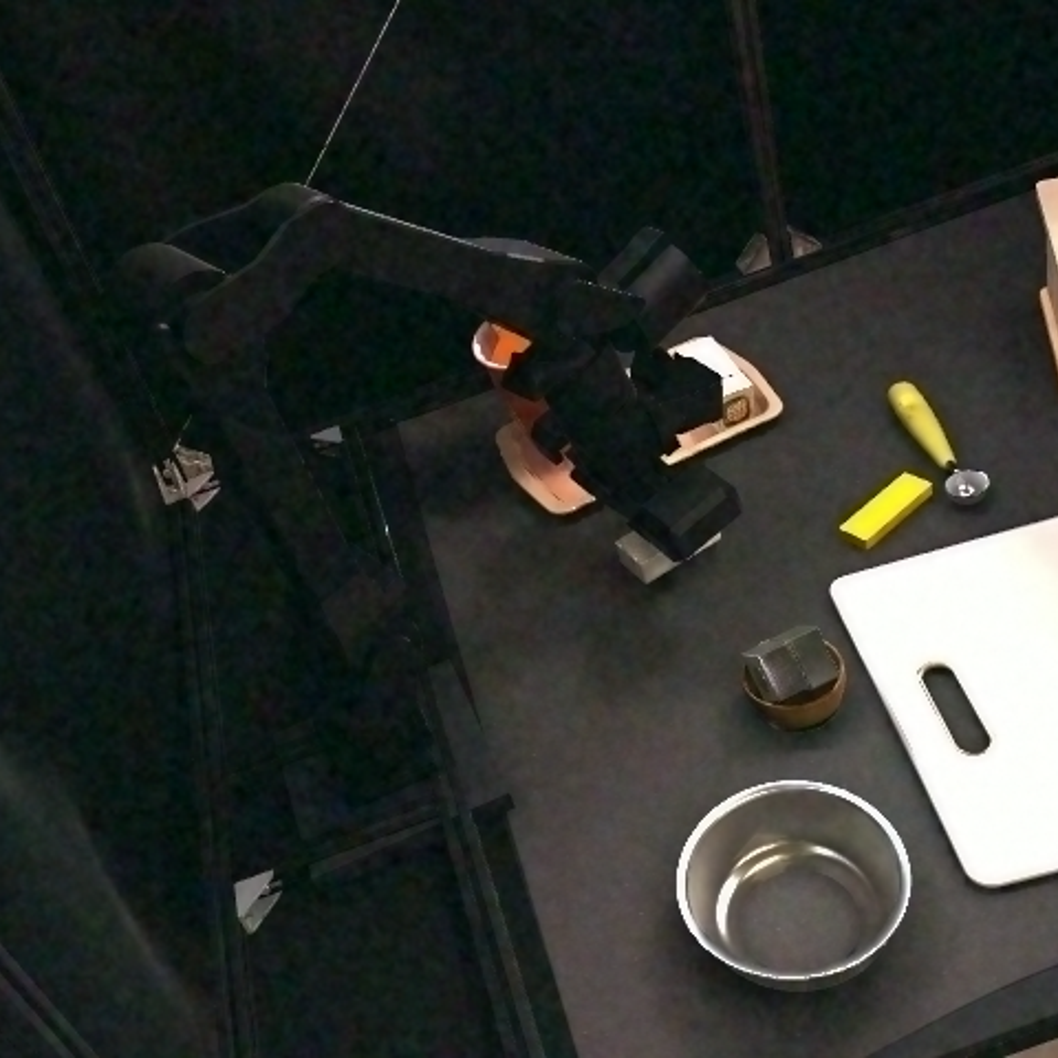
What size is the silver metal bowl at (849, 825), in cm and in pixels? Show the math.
Physical span ≈ 12.7 cm
Edge pixels: (703, 818), (884, 945)
Span in pixels = √((884 − 703)² + (945 − 818)²) = 221 px
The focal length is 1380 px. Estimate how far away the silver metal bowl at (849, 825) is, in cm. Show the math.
Distance from the camera = focal length × physical span / span in pixels = 1380 × 12.7 / 221 = 79.3 cm
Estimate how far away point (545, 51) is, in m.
1.139
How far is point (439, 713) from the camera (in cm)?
97.4
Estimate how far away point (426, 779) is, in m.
0.934
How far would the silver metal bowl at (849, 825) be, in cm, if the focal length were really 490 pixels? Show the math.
Distance from the camera = focal length × physical span / span in pixels = 490 × 12.7 / 221 = 28.2 cm
